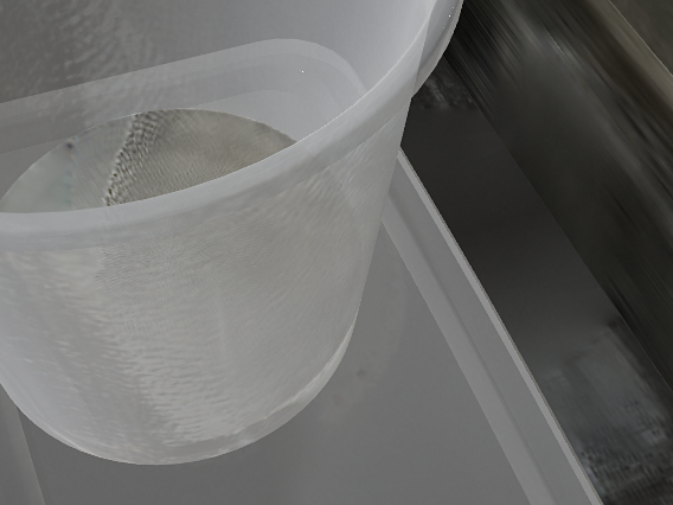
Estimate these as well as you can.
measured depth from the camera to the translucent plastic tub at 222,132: 28.1 centimeters
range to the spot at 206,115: 28.2 centimeters
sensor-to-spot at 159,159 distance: 27.6 centimeters
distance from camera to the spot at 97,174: 27.3 centimeters
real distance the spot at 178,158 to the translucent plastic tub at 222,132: 1.2 centimeters
